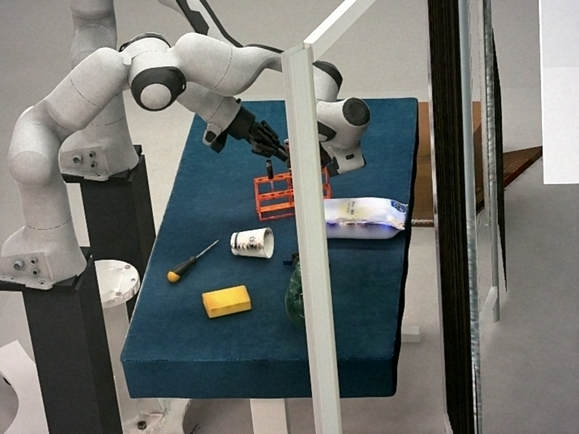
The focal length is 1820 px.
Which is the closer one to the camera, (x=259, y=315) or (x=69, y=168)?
(x=259, y=315)

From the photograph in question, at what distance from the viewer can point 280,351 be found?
3979 millimetres

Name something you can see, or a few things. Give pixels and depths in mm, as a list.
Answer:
- white paper cup (260, 248): 4269 mm
- orange rack (292, 203): 4505 mm
- yellow sponge (229, 299): 4116 mm
- white bag (372, 224): 4306 mm

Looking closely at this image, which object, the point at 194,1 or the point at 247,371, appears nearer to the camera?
the point at 247,371

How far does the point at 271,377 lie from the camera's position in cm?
397.9

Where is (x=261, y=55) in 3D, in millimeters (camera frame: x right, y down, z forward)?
(-62, -366, 4118)

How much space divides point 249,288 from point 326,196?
1.403 ft

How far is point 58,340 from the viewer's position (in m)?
4.353

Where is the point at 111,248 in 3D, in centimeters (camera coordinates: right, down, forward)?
(-46.8, 8.3, 480.1)

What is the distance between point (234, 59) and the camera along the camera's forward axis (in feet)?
13.303

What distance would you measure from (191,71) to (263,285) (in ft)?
1.754

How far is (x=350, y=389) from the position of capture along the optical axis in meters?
3.976

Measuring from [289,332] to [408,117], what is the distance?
1.009 metres

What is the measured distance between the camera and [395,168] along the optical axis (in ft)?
15.154

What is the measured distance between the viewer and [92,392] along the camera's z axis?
4419 mm

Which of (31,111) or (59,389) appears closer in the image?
(31,111)

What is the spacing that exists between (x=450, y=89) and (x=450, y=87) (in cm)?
1.7

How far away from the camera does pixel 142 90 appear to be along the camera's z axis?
3.983 m
